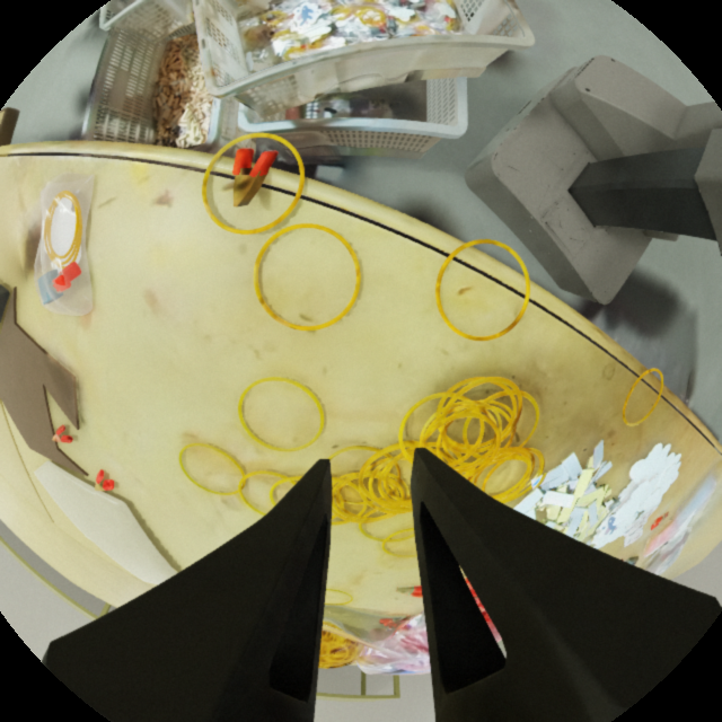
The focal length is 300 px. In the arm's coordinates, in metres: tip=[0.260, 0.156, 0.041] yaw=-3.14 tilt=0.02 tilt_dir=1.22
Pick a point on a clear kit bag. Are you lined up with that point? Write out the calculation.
Clear kit bag: pixel (68, 292)
Where the gripper would land: (368, 369)
Offset right in the picture ≈ -0.169 m
Offset up in the picture ≈ 0.052 m
Picture right, in the arm's axes = (cos(yaw), sin(yaw)) = (cos(-3.14), sin(-3.14)) = (-1.000, -0.002)
Picture up, in the arm's axes = (-sin(yaw), cos(yaw)) = (0.002, -1.000)
Move = offset right × picture right + offset up × picture up = -0.169 × (-1.000, -0.002) + 0.052 × (0.002, -1.000) = (0.169, -0.052) m
Goal = tip + move = (0.260, 0.156) + (0.169, -0.052) = (0.429, 0.104) m
Distance to move = √(0.169² + (-0.052)²) = 0.177 m
Lined up (within 0.02 m)? 0.177 ≥ 0.02, so no
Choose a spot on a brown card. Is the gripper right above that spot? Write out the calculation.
Brown card: pixel (33, 423)
Where the gripper would land: (368, 369)
Offset right in the picture ≈ -0.326 m
Offset up in the picture ≈ -0.062 m
Picture right, in the arm's axes = (cos(yaw), sin(yaw)) = (cos(-3.14), sin(-3.14)) = (-1.000, -0.002)
Picture up, in the arm's axes = (-sin(yaw), cos(yaw)) = (0.002, -1.000)
Move = offset right × picture right + offset up × picture up = -0.326 × (-1.000, -0.002) + (-0.062) × (0.002, -1.000) = (0.326, 0.063) m
Goal = tip + move = (0.260, 0.156) + (0.326, 0.063) = (0.586, 0.219) m
Distance to move = √(0.326² + 0.063²) = 0.332 m
Lined up (within 0.02 m)? 0.332 ≥ 0.02, so no
